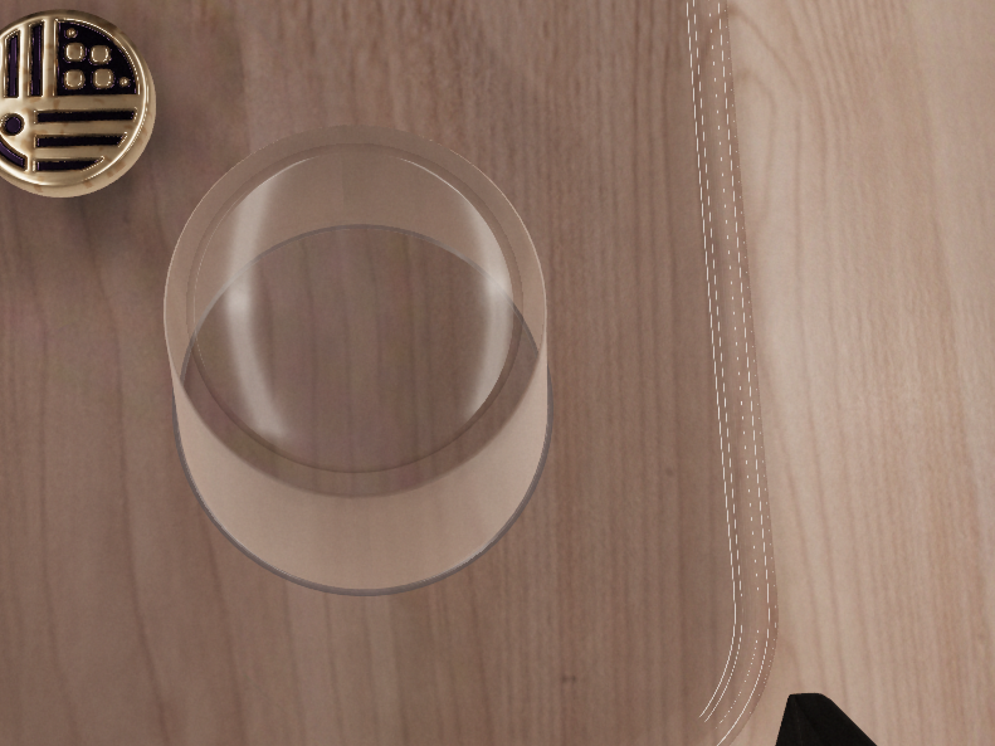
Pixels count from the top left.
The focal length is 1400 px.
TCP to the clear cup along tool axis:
4.7 centimeters.
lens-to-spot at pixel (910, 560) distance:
25.8 centimeters.
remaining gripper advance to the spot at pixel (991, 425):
12.0 centimeters.
